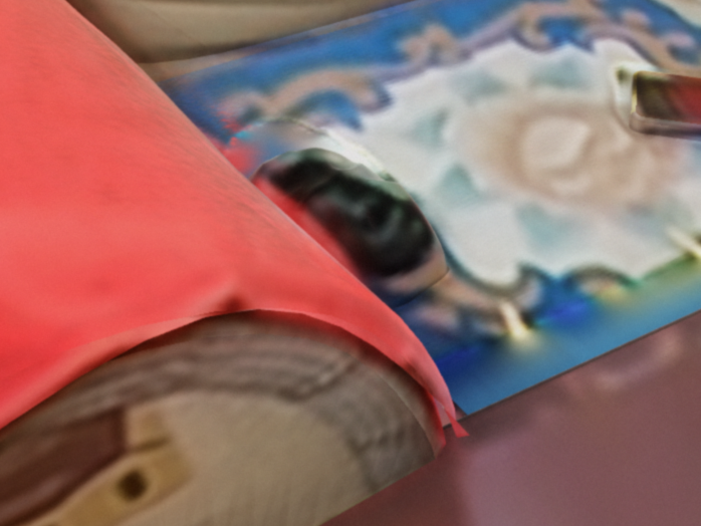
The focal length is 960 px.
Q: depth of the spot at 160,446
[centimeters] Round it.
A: 31 centimeters
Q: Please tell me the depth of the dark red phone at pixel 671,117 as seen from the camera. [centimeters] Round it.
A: 67 centimeters
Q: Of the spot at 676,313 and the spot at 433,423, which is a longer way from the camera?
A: The spot at 676,313
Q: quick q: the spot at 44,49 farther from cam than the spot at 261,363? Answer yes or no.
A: Yes
